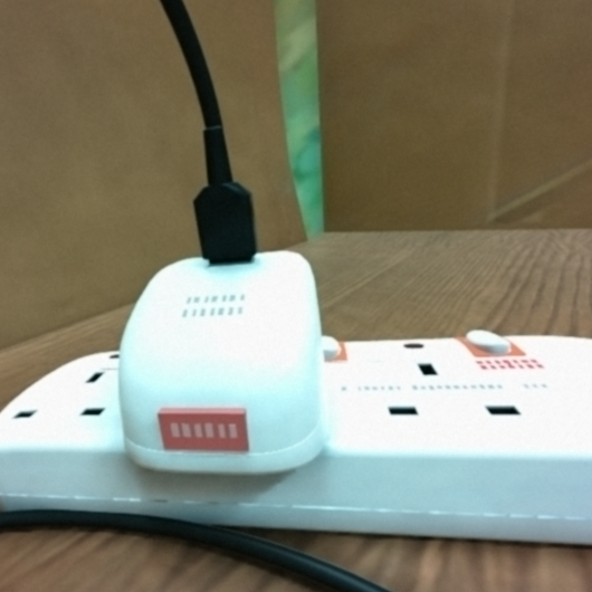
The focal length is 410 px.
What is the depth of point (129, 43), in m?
0.332
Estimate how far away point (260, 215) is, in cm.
46.7
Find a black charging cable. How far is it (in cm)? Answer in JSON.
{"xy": [289, 559], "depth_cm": 8.9}
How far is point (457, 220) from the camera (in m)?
0.482
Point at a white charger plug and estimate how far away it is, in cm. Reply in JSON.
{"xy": [196, 400], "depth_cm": 8.3}
